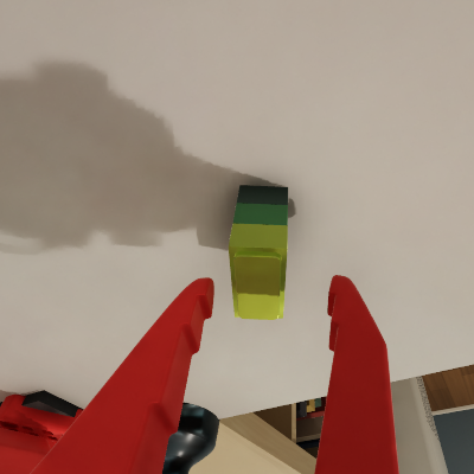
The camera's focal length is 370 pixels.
left or right from the fingertips to the point at [39, 416]: left
the point at [50, 412] from gripper fingertips (centimetres): 20.3
remaining stroke from the gripper tips to the point at [39, 416] (centimetres): 1.7
